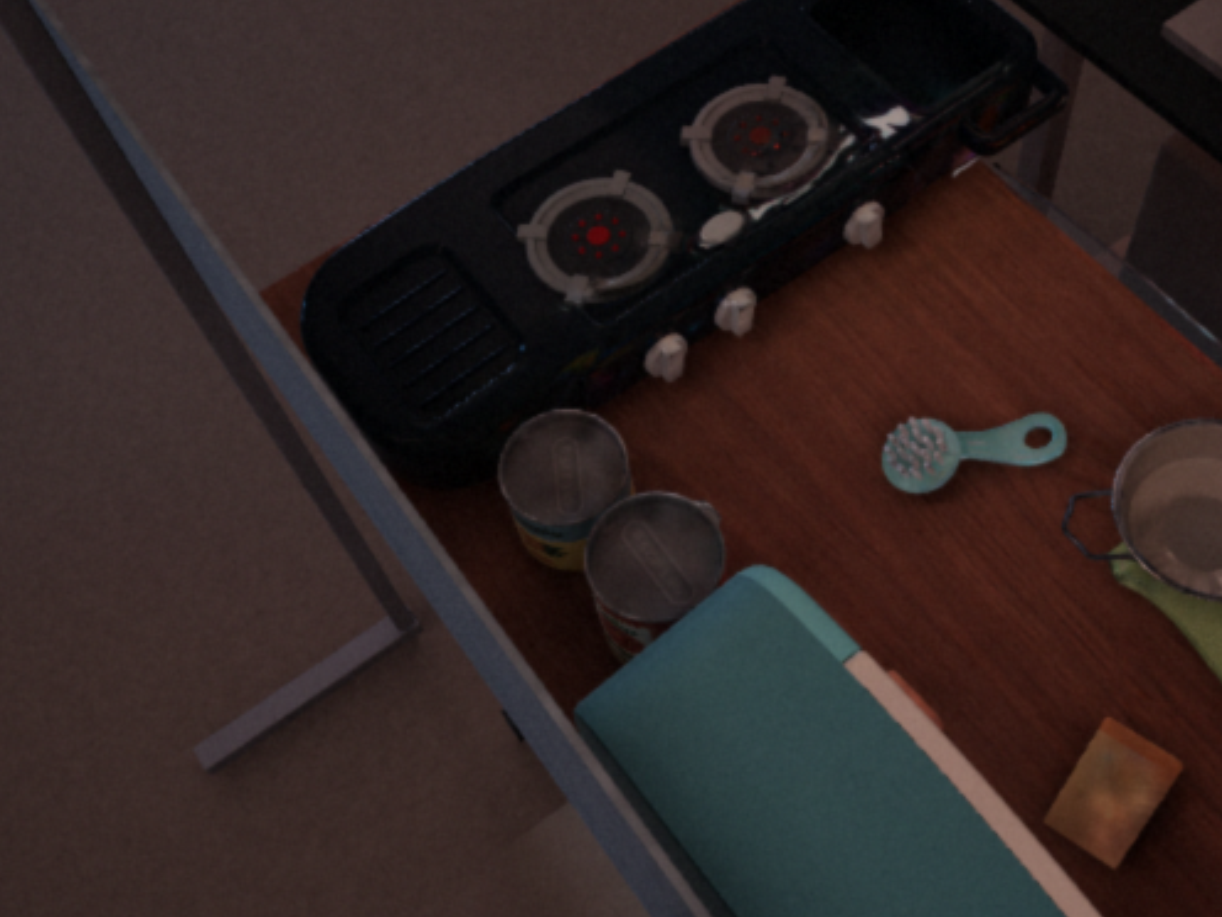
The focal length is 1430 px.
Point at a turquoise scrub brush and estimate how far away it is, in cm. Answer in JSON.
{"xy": [937, 454], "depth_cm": 72.4}
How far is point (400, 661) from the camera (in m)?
1.513
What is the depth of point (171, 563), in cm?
160.1
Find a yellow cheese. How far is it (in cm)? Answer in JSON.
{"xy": [1114, 797], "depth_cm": 64.6}
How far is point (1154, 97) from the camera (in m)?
0.865
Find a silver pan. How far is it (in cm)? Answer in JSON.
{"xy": [1210, 476], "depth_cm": 72.2}
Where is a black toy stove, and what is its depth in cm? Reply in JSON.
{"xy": [553, 232], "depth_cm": 80.0}
